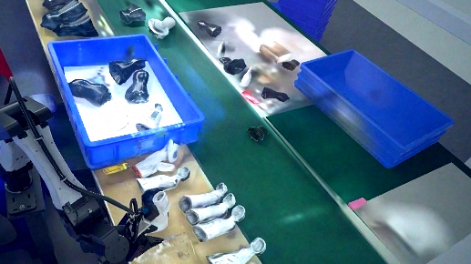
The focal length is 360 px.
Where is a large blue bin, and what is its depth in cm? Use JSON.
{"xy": [123, 149], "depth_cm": 116.5}
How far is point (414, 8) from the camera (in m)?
0.660
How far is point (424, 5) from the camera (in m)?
0.644
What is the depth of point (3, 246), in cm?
151.7
